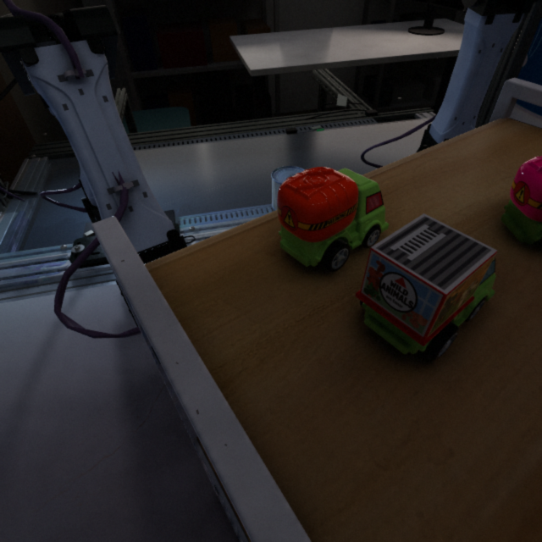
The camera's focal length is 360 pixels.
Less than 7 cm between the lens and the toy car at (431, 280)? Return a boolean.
false
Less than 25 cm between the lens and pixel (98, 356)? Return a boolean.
false
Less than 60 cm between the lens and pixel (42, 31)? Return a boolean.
true
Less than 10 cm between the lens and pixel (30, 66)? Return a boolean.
false
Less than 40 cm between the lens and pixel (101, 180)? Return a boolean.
true
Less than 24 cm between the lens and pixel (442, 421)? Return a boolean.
true
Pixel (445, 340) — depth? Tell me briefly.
In this image, the depth of pixel (445, 340) is roughly 11.4 cm.
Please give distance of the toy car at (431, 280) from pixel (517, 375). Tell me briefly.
The segment joining the toy car at (431, 280) and pixel (517, 375) has a length of 5.3 cm.
